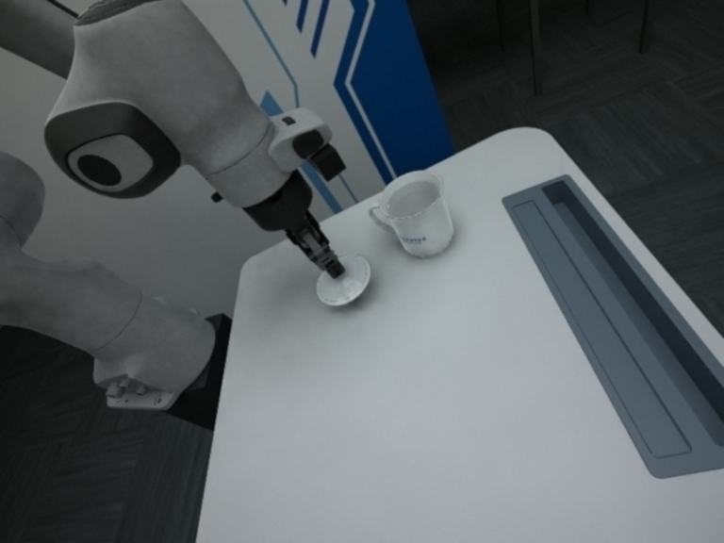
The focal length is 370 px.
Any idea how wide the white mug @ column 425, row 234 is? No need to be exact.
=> 0.12m
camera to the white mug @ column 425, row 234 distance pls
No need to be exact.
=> 0.50m
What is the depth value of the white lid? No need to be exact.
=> 0.51m
